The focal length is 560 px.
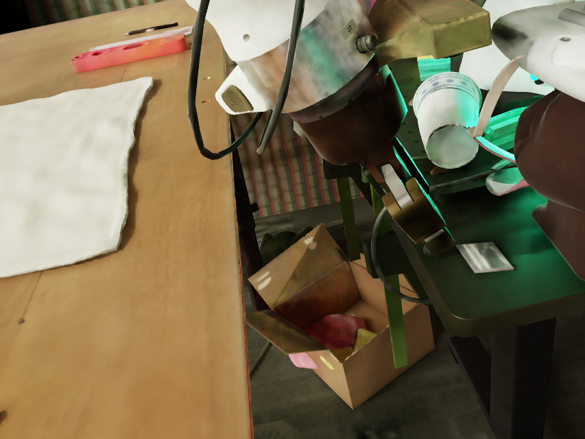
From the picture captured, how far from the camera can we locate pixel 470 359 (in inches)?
46.78

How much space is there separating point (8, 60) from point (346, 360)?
0.854m

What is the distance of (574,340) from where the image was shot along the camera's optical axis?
1.315m

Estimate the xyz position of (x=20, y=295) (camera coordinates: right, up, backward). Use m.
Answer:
(-0.187, -0.052, -0.388)

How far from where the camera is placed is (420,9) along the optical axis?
1.150ft

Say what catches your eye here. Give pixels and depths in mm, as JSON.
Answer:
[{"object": "spirit level", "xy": [149, 48], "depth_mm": 822}, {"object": "flat silvery plate", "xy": [492, 258], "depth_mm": 452}, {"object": "paper cup", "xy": [435, 105], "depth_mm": 546}, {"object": "cloth towel", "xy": [29, 160], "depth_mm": 580}]

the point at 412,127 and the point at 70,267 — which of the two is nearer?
the point at 70,267

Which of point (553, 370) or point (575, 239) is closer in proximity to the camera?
point (575, 239)

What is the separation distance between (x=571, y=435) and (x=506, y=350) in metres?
0.395

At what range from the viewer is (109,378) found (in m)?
0.308

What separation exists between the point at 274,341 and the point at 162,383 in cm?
90.6

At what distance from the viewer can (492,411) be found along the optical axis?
1040 millimetres

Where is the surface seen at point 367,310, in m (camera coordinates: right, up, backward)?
(0.205, -0.247, -1.518)

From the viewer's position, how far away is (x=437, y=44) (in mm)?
327

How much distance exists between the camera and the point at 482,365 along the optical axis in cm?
116.9

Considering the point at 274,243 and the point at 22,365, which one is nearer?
the point at 22,365

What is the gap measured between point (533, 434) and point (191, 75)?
3.045 feet

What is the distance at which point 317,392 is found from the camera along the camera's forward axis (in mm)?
1328
